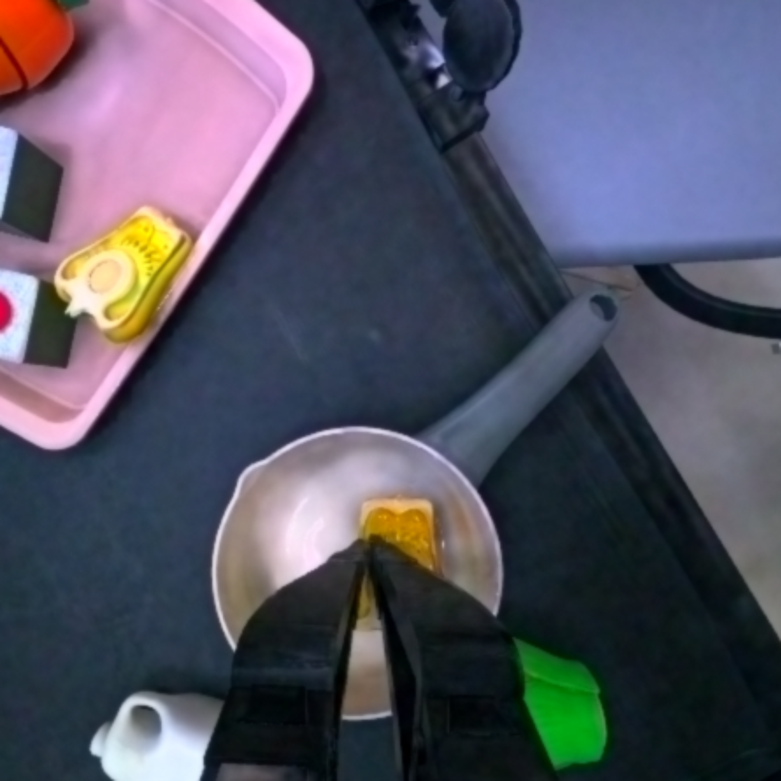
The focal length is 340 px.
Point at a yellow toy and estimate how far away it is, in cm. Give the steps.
Location: (120, 290)
Edges: (89, 319), (155, 208)
Size in pixels = √((155 - 89)² + (319 - 208)²) = 129 px
True size ≈ 5.7 cm
Distance from the camera = focal length × true size / size in pixels = 340 × 5.7 / 129 = 15.0 cm
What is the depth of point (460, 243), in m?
0.162
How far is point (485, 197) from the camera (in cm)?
16.2
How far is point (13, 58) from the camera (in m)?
0.146
